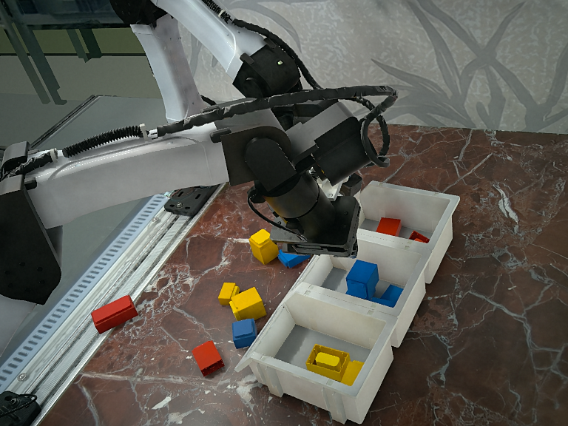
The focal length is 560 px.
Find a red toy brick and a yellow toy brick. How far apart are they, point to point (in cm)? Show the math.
Red toy brick: at (202, 357), depth ≈ 76.9 cm
Yellow toy brick: at (251, 300), depth ≈ 81.0 cm
Offset in the image plane ≈ 9.7 cm
Depth offset = 81.0 - 76.9 = 4.1 cm
Straight-line distance = √(offset in the image plane² + depth offset²) = √(9.7² + 4.1²) = 10.5 cm
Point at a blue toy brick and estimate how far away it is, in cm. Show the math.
Pixel: (364, 273)
Opposite edges: (349, 271), (375, 286)
Size in pixels = √((375 - 349)² + (286 - 271)²) = 30 px
Physical size ≈ 4.5 cm
Distance from the camera = focal length × physical size / size in pixels = 560 × 4.5 / 30 = 84.0 cm
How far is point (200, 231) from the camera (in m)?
1.009
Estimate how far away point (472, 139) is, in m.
1.062
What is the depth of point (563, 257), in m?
0.801
